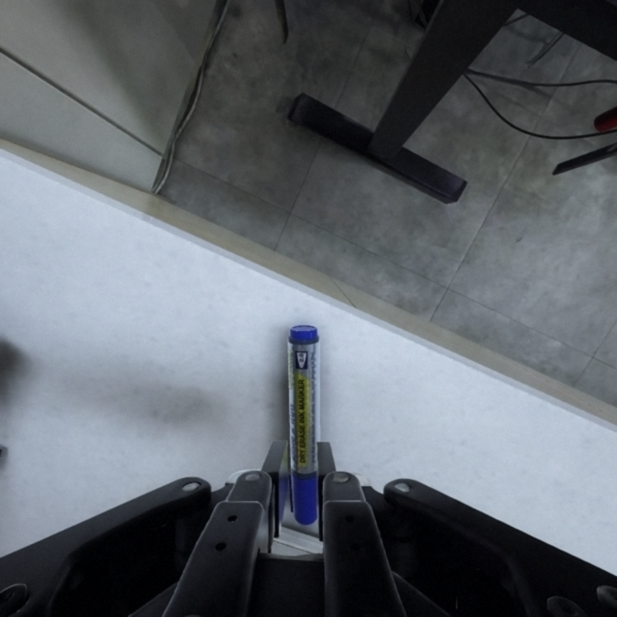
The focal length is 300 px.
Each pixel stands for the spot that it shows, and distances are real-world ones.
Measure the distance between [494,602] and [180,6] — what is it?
1037mm

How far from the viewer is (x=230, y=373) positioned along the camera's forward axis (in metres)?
0.193

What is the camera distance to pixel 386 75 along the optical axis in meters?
0.924

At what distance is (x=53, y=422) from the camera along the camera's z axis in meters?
0.199

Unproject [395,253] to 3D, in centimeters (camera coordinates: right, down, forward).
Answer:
(29.3, -18.5, 101.7)

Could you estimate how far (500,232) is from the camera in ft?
3.295

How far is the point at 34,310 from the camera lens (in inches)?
7.32

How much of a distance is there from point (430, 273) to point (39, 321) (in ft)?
3.378

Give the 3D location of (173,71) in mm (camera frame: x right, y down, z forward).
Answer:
(-340, -596, 760)

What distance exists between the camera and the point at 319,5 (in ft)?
2.926

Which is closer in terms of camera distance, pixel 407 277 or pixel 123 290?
pixel 123 290

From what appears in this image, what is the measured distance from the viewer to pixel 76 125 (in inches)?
22.47

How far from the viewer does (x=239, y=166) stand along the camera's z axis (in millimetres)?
970

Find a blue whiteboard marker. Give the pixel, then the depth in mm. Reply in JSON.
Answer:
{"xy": [307, 345], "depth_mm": 170}

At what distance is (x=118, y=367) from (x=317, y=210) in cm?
89.0

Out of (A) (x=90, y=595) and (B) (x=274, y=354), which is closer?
(A) (x=90, y=595)

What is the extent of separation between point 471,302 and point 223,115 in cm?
101.5

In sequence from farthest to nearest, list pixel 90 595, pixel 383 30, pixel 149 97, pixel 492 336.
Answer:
1. pixel 492 336
2. pixel 383 30
3. pixel 149 97
4. pixel 90 595
